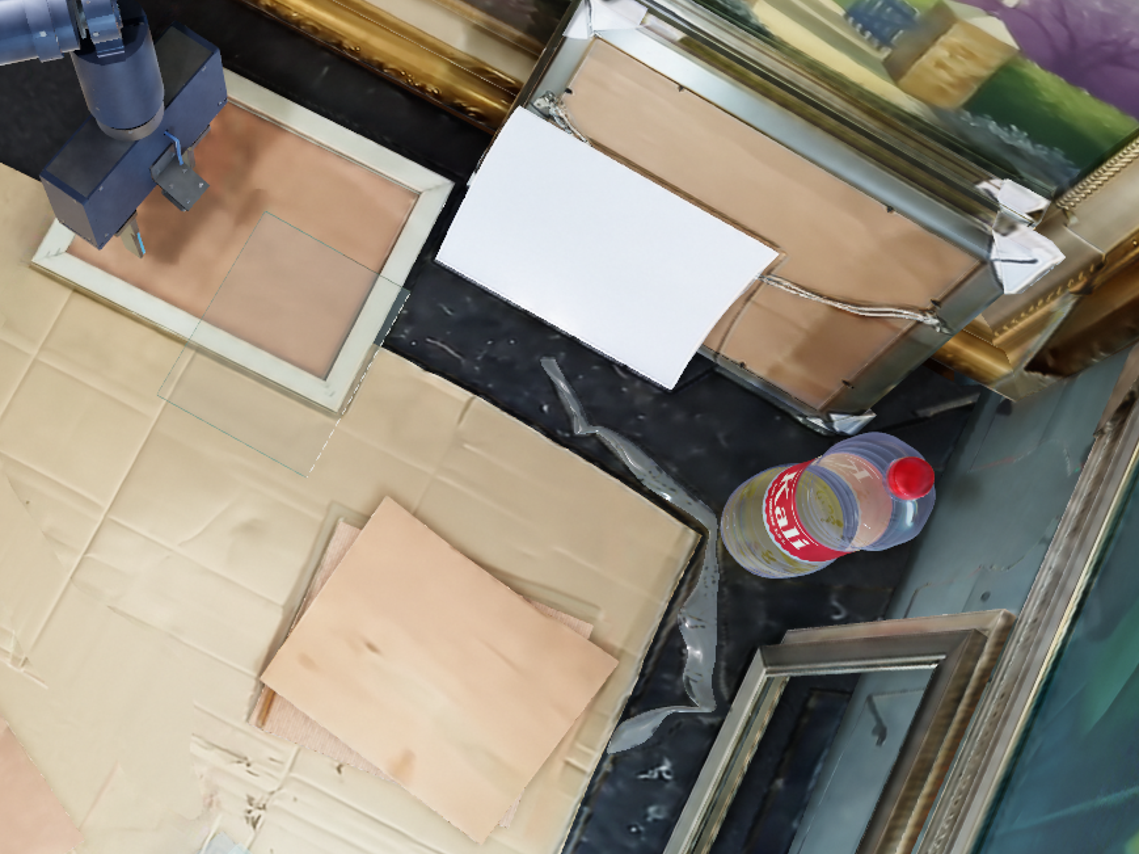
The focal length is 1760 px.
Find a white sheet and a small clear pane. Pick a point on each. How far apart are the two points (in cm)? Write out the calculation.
White sheet: at (625, 305), depth ≈ 158.0 cm
Small clear pane: at (286, 350), depth ≈ 156.8 cm
Difference across the image ≈ 30.7 cm
Depth difference = 158.0 - 156.8 = 1.2 cm
Straight-line distance = √(difference across the image² + depth difference²) = √(30.7² + 1.2²) = 30.7 cm
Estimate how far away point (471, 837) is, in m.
1.52
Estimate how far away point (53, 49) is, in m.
1.14
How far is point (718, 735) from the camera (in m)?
1.57
